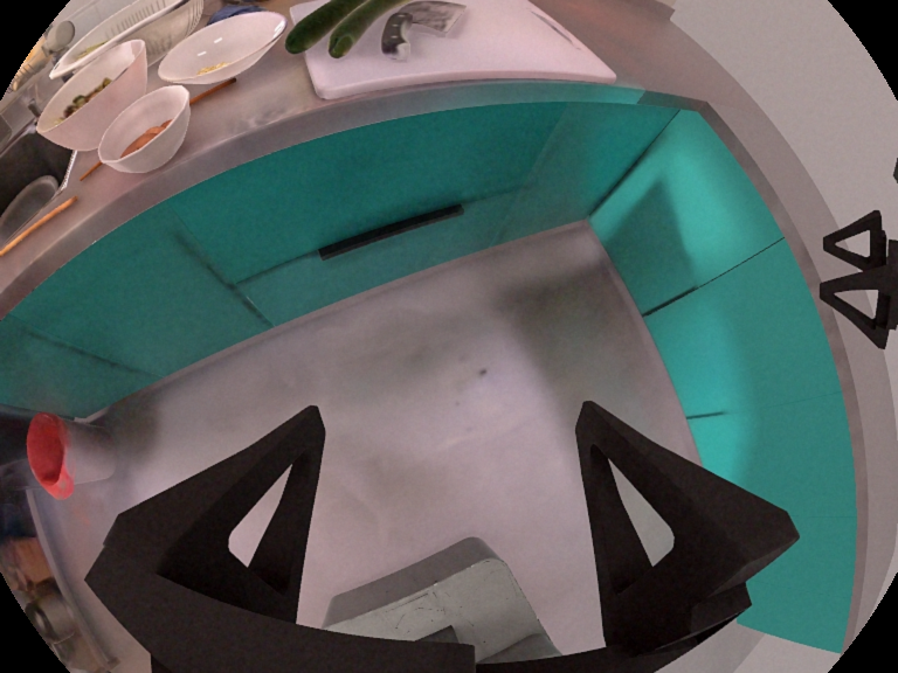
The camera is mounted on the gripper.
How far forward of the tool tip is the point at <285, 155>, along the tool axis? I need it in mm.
369
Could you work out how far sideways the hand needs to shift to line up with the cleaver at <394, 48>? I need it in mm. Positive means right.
-66
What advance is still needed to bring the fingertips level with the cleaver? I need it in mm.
348
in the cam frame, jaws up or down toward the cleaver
up
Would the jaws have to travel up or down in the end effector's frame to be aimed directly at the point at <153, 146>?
up
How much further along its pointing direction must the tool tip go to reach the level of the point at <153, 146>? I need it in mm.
186
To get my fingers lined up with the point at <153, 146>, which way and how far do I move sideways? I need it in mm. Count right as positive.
-278
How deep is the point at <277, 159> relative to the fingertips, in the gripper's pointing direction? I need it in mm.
364
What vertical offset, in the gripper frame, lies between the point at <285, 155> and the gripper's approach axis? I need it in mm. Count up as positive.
+84
